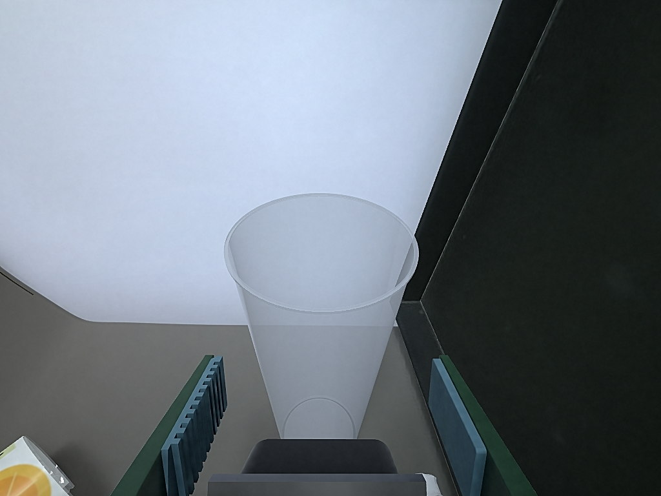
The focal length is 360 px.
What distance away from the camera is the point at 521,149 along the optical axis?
21.1cm

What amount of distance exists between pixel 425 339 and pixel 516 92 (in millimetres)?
194

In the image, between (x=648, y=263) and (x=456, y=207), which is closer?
(x=648, y=263)

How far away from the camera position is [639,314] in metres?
0.15

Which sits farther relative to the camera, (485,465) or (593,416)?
(593,416)

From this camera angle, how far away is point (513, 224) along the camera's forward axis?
216 millimetres

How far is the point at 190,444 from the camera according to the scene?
0.11m

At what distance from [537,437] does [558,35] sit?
0.710 ft

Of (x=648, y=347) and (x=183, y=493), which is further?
(x=648, y=347)

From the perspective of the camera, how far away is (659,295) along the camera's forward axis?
13.9 centimetres

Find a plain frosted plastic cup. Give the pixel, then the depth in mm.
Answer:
[297, 296], 216 mm

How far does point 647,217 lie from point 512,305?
0.292 ft

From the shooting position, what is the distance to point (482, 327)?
24.4 cm

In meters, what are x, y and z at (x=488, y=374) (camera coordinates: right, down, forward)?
(0.105, 0.085, 0.237)

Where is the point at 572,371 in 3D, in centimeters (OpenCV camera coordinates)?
(12.0, 6.1, 17.6)

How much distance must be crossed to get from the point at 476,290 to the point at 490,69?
0.14 metres

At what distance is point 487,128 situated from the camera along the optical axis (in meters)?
0.23

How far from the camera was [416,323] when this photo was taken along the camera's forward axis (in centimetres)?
31.2
